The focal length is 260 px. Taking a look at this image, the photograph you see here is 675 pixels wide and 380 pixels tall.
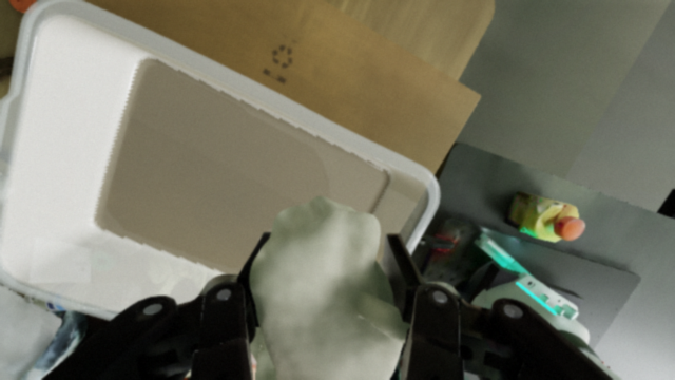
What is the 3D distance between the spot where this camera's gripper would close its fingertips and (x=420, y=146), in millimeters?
239

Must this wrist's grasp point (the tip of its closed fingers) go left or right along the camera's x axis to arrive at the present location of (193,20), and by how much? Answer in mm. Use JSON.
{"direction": "left", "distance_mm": 150}

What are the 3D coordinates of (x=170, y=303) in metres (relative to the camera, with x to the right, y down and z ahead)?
(-0.050, 0.034, 0.078)

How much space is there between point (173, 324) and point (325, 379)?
5.2cm

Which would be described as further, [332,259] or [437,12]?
[437,12]

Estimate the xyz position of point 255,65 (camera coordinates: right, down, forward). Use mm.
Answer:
(-91, -138, 293)

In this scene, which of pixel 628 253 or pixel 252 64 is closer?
pixel 252 64

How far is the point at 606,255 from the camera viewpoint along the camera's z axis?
22.35 inches

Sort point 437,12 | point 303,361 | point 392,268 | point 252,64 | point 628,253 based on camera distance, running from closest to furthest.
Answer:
point 303,361 < point 392,268 < point 252,64 < point 437,12 < point 628,253

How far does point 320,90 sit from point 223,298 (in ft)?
0.88

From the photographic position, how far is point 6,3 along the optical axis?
477 mm

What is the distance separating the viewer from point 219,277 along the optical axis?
0.10m

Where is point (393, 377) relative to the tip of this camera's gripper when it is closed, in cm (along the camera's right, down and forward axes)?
(11.6, 35.1, 39.9)

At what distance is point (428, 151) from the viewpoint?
1.092ft

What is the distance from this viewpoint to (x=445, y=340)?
67 mm

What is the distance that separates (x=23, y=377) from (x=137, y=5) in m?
0.87

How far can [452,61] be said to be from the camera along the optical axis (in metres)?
0.55

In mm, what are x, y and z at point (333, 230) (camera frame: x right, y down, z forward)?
(-1, 15, 97)

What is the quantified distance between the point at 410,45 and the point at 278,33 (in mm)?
353

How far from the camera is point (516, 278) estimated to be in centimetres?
49.1

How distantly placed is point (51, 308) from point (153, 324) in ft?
2.63

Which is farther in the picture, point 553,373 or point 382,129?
point 382,129

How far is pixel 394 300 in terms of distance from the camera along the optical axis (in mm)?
105

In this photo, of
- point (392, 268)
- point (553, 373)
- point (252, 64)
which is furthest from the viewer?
point (252, 64)

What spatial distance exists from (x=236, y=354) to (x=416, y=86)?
1.047 feet

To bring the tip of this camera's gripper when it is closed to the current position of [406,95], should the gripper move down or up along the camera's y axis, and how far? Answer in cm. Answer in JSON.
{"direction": "up", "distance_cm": 13.9}

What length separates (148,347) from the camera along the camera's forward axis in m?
0.07
